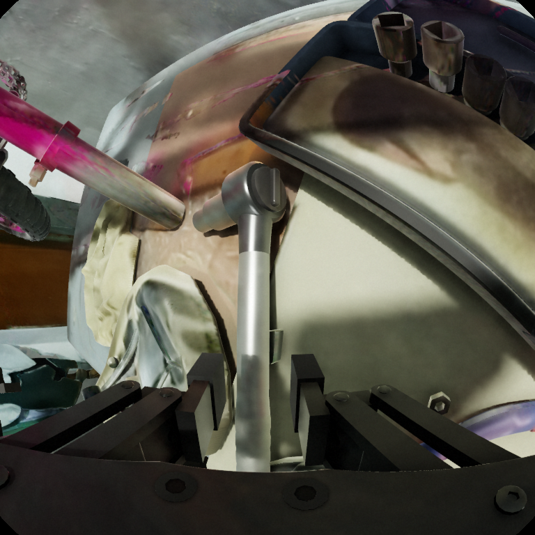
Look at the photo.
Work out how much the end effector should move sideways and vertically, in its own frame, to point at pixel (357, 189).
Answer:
1.5 in right, 2.6 in up.
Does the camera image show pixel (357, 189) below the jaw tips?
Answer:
No.
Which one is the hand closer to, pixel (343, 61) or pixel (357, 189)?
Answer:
Pixel (357, 189).
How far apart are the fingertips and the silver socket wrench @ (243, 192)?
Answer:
~3.2 in.
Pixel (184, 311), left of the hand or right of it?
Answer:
Left.
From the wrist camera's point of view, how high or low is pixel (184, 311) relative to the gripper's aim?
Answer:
0.4 in up.
